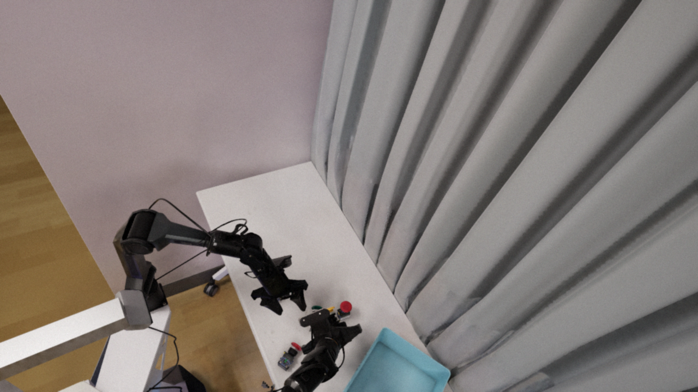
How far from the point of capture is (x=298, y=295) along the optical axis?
1107 millimetres

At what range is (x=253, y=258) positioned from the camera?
41.11 inches

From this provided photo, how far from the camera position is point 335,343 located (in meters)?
1.040

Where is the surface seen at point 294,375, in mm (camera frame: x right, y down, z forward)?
(-113, 372, 889)

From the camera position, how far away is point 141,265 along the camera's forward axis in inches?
44.58

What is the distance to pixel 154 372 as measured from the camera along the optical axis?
1.239m

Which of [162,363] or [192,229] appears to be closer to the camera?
[192,229]

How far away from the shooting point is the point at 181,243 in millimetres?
1016

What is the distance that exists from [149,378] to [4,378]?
61.6 cm

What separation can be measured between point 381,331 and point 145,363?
688 mm

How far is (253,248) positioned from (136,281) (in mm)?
379

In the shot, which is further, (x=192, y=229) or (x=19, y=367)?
(x=192, y=229)

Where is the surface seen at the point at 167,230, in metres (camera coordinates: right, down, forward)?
(-0.421, 0.079, 0.998)

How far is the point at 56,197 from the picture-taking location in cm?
232.6

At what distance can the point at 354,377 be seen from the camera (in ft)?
4.139

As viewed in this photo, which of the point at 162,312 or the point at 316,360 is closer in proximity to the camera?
the point at 316,360

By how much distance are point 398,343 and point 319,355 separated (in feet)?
1.514

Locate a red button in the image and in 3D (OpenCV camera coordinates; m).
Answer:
(293, 353), at (-0.168, 0.473, 1.291)
